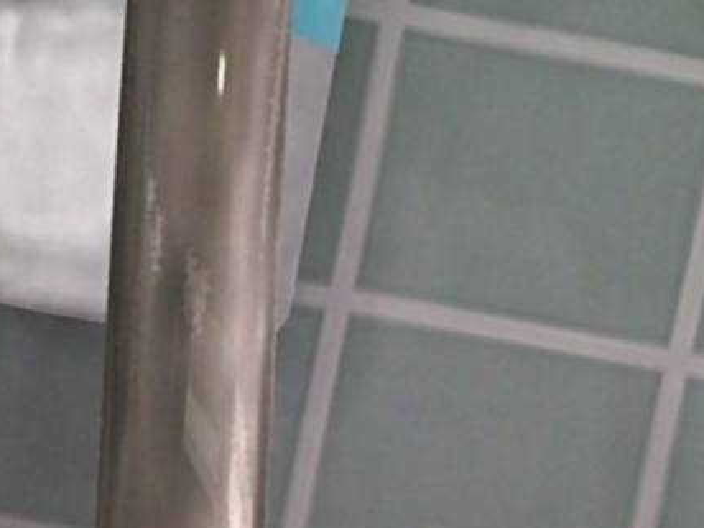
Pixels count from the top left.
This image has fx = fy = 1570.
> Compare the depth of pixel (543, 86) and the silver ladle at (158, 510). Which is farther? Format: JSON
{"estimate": "pixel (543, 86)"}
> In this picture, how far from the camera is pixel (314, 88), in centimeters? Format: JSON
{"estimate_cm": 17.8}
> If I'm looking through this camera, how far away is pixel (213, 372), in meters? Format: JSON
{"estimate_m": 0.080}
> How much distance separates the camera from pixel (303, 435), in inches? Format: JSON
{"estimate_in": 8.4}
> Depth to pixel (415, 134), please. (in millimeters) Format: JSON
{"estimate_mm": 214}
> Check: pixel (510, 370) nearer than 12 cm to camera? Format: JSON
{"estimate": false}
